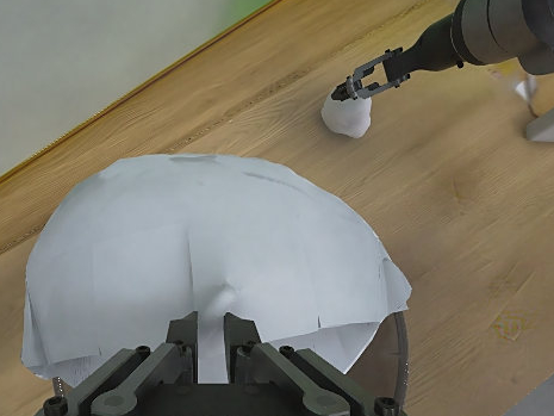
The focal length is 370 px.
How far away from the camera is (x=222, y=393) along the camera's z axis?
0.096 meters

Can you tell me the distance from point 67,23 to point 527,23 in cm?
46.7

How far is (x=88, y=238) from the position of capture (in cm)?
22.1

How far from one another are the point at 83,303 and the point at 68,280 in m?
0.022

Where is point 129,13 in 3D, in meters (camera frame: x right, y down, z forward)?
(-0.212, -0.261, 0.515)

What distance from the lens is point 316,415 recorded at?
83 millimetres

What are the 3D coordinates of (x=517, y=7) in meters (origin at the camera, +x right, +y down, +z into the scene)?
(0.175, -0.148, 0.359)

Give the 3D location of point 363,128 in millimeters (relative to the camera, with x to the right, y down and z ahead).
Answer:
(119, -114, 633)

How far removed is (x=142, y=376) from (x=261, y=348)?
0.131 feet

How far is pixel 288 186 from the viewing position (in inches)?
10.78

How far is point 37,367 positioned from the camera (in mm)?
220

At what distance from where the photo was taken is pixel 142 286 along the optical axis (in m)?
0.203

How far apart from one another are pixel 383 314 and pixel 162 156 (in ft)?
0.630

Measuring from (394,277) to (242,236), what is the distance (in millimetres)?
126

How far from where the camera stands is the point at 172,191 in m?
0.227

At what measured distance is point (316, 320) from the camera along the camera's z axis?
0.213 metres

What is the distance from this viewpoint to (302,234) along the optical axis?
0.789 ft
